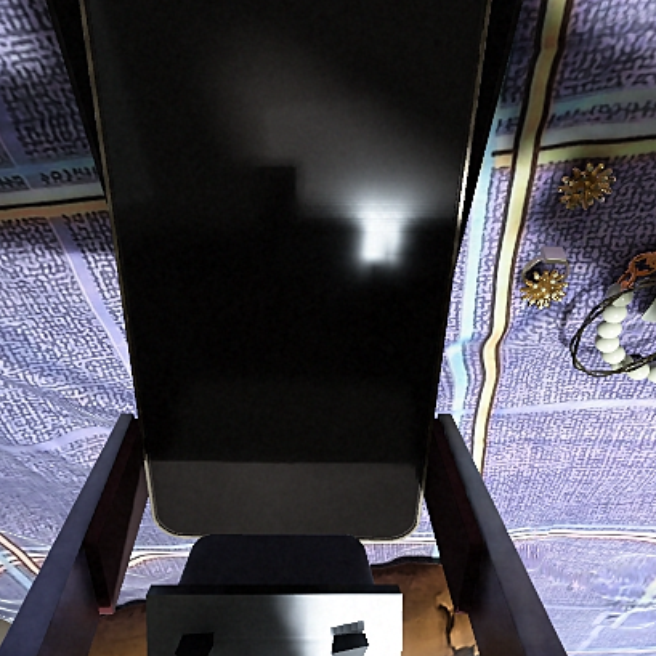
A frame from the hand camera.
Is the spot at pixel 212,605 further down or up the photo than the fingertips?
In the photo, the spot at pixel 212,605 appears further down.

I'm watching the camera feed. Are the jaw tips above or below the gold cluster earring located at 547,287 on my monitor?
In the photo, the jaw tips are below the gold cluster earring located at 547,287.

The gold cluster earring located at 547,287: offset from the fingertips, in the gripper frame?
You'd move 4.0 inches right, 0.6 inches up and 3.0 inches forward.

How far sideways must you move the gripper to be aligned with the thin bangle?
4.5 inches right or so.

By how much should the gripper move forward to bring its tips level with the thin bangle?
It's 2.8 inches.

